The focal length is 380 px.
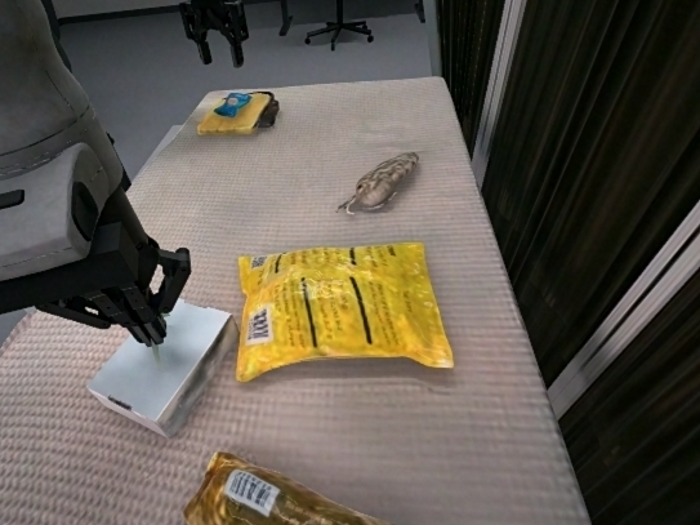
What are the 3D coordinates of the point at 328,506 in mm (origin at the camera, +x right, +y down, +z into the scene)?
(-17, 181, 270)

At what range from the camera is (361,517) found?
26.3cm

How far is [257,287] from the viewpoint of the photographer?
44.1cm

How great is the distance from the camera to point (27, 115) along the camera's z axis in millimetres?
171

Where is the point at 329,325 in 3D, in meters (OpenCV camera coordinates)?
(-0.023, 0.066, 0.384)

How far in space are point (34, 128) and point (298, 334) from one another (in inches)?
10.74

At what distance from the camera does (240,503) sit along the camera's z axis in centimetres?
26.0

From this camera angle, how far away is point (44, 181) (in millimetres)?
177

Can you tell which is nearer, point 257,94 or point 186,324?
point 186,324

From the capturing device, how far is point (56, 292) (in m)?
0.19

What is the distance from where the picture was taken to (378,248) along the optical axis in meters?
0.48

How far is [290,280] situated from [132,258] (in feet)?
0.70

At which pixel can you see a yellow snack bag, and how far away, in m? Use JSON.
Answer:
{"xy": [325, 325], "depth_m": 0.383}

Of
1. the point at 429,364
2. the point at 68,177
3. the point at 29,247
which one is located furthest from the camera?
the point at 429,364

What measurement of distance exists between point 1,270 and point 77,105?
9.8 centimetres

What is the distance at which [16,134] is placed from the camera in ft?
0.56

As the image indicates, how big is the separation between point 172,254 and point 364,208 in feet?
1.12

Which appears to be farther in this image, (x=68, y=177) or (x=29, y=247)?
(x=68, y=177)
